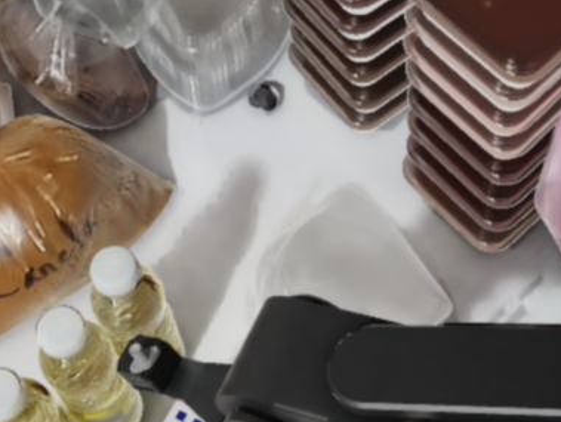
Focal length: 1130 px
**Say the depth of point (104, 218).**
0.851 meters

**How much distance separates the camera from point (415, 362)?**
0.512 meters

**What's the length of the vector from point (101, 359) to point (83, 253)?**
0.138 meters

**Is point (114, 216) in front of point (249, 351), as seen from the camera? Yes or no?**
No

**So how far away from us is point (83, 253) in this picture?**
0.846 meters

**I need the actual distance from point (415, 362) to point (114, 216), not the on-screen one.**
0.403 meters

